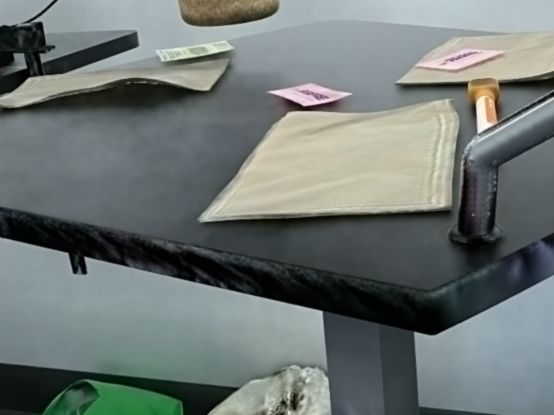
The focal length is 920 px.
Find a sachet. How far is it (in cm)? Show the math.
Location: (161, 53)
Edge pixels: (159, 56), (231, 46)
Size in the image = √((231 - 159)² + (56 - 46)²) = 73 px
Actual size ≈ 6.2 cm
Depth = focal length · actual size / size in the image = 920 · 6.2 / 73 = 78.1 cm
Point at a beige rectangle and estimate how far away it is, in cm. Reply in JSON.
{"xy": [283, 175], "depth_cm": 43.8}
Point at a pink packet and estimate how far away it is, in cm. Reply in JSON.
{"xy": [305, 97], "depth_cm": 58.5}
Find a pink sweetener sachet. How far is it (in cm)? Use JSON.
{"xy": [453, 59], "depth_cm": 64.6}
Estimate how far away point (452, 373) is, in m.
1.735
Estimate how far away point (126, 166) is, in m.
0.487
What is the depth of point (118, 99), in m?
0.656
